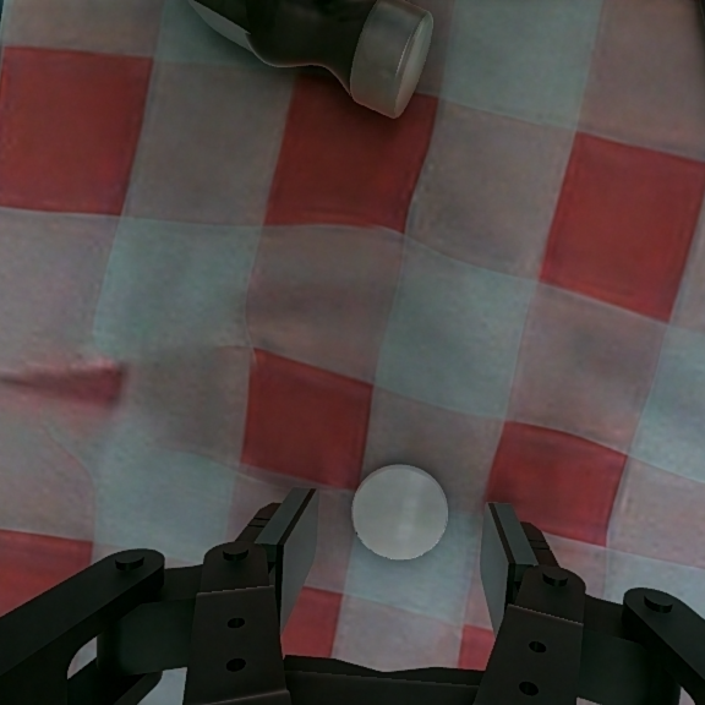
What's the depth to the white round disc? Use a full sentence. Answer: The depth of the white round disc is 16 centimetres.
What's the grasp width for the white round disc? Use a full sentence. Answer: A gripper closing on the white round disc needs an opening of about 3 centimetres.
